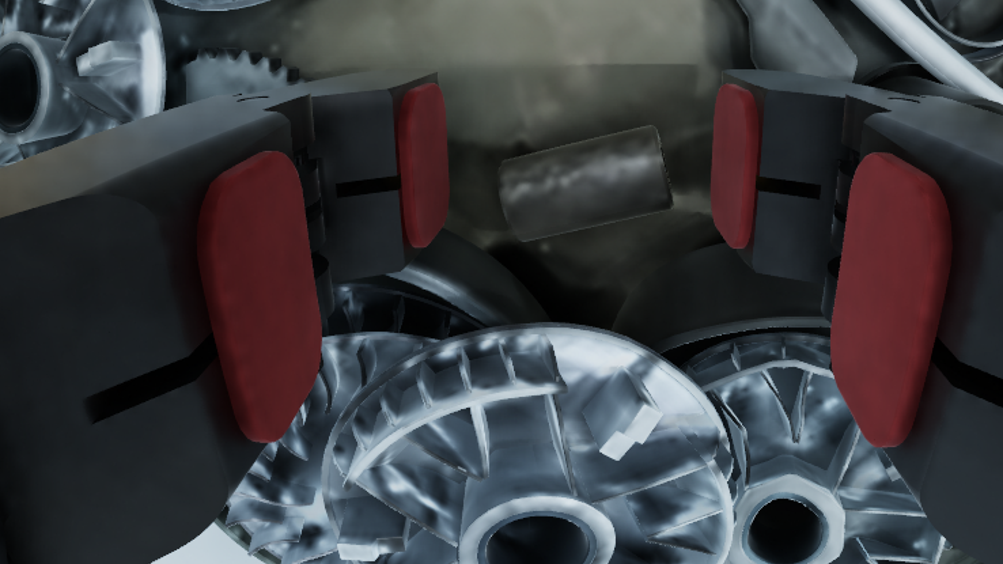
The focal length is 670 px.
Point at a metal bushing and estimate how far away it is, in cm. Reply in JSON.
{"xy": [574, 182], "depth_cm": 17.5}
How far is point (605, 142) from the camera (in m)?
0.18
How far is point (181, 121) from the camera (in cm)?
8.6
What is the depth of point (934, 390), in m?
0.07
